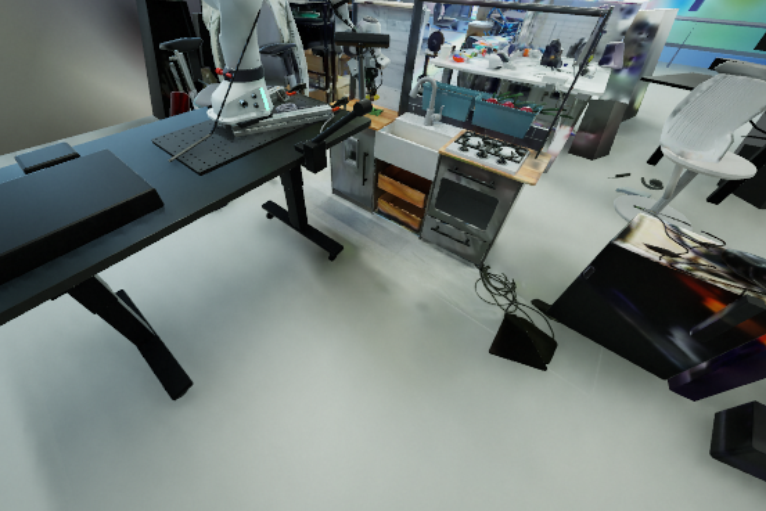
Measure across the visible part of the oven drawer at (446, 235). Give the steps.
Real span ≈ 33.1 cm
Opposite edges: (424, 224), (484, 254)
Span in the image = √((484 - 424)² + (254 - 224)²) = 67 px
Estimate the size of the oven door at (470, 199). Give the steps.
Real span ≈ 32.5 cm
Opposite edges: (435, 187), (505, 212)
Span in the image = √((505 - 435)² + (212 - 187)²) = 74 px
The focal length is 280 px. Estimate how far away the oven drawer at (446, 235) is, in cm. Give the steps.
Depth = focal length · real span / span in the image = 280 · 33.1 / 67 = 138.3 cm
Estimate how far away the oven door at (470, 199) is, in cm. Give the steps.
Depth = focal length · real span / span in the image = 280 · 32.5 / 74 = 123.0 cm
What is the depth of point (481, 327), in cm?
121.8
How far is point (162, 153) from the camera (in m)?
0.892
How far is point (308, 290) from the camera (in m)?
1.339
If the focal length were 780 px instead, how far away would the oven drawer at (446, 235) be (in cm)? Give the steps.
Depth = focal length · real span / span in the image = 780 · 33.1 / 67 = 385.3 cm
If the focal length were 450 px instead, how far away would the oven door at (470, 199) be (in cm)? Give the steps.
Depth = focal length · real span / span in the image = 450 · 32.5 / 74 = 197.6 cm
